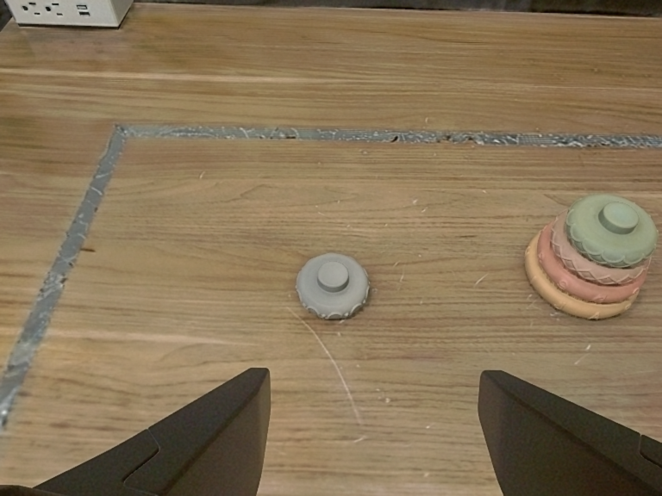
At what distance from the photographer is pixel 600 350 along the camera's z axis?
1.286 feet

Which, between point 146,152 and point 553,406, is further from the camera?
point 146,152

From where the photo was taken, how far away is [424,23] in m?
0.676

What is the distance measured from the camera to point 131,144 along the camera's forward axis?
1.737 feet

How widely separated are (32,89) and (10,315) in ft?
1.024

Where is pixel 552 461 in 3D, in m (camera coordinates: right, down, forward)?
(0.033, 0.031, 0.073)

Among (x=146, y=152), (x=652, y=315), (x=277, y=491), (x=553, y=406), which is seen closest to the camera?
(x=553, y=406)

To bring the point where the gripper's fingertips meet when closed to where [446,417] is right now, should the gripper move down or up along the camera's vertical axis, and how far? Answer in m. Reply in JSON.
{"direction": "down", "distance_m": 0.092}

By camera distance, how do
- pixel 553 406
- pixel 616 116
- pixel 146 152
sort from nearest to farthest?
1. pixel 553 406
2. pixel 146 152
3. pixel 616 116

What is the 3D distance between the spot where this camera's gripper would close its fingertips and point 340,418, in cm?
27.1

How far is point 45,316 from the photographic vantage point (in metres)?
0.407

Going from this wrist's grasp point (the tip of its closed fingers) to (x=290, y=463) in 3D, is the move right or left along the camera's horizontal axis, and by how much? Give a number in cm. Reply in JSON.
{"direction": "left", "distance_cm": 3.7}

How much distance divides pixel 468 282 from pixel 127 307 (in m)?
0.290

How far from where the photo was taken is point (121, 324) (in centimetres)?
40.3

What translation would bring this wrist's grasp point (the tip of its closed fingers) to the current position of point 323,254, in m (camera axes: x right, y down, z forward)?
(-0.015, -0.025, 0.323)

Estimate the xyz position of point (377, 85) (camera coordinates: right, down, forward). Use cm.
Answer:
(5.6, -19.4, 59.3)

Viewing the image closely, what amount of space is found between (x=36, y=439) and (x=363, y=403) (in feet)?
0.763

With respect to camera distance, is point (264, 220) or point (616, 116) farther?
point (616, 116)

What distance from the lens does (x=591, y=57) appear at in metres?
0.631

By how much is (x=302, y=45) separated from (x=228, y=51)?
0.309 ft

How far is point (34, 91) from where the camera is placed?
58.2 cm

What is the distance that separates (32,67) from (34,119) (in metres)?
0.104

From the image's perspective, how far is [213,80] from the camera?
1.958ft

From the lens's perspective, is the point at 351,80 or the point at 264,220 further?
the point at 351,80

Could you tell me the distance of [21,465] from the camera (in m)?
0.339

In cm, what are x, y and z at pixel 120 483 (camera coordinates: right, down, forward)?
(-2.3, 2.6, 5.5)

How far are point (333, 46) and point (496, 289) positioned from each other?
15.43 inches
